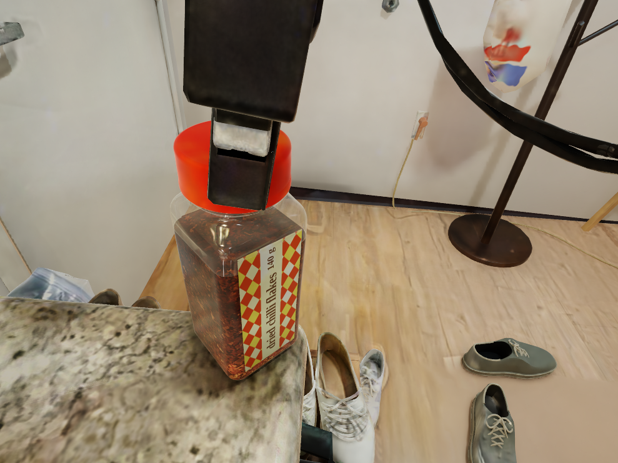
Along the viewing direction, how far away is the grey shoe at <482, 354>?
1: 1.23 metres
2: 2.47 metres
1
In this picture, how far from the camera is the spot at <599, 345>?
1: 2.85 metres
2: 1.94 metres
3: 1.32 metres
3
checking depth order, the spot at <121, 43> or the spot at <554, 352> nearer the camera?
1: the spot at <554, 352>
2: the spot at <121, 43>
2
